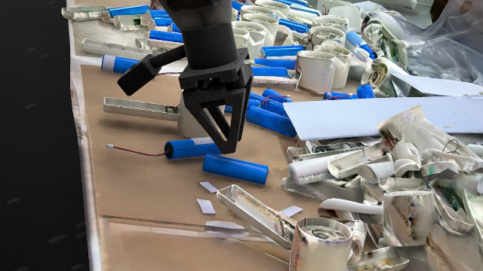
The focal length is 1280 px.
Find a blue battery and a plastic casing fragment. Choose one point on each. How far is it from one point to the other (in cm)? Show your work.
Blue battery: at (217, 162), depth ≈ 146.0 cm
Plastic casing fragment: at (389, 125), depth ≈ 147.1 cm
Gap in the image plane ≈ 20.1 cm
Depth gap = 147.1 - 146.0 = 1.1 cm
Total distance = sqrt(gap in the image plane^2 + depth gap^2) = sqrt(20.1^2 + 1.1^2) = 20.1 cm
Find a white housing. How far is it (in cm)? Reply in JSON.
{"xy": [315, 254], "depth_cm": 123.0}
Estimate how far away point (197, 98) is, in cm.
140.4
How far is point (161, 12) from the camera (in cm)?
200.2
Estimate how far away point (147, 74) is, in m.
1.428
